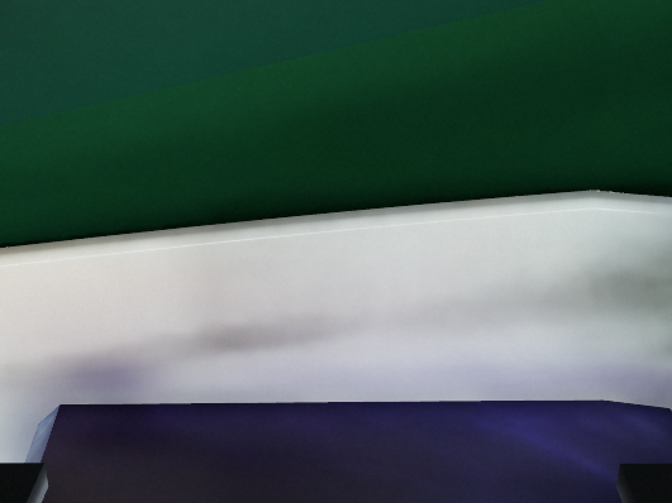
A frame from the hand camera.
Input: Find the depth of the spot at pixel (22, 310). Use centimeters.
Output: roughly 13.1 centimeters
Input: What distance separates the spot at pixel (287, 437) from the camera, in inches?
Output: roughly 5.3 inches
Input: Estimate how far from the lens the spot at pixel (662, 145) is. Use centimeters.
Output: roughly 12.1 centimeters
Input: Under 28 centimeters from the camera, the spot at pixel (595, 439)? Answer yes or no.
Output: yes
